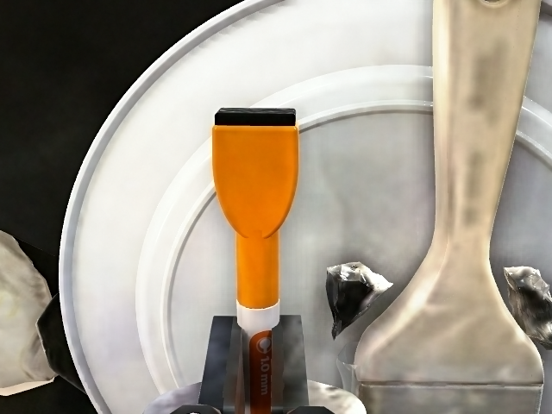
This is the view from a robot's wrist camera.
For this image, determine the depth of the spot at pixel (x=185, y=206). In millimeters, please. Number only. 157
How far away from the viewer does the spot at pixel (x=419, y=400) sit, in millimeters? Number only. 158
Work out how much farther the spot at pixel (x=116, y=51) lies from the camera than the spot at pixel (x=520, y=240) does. In millimeters, please. Number only. 76
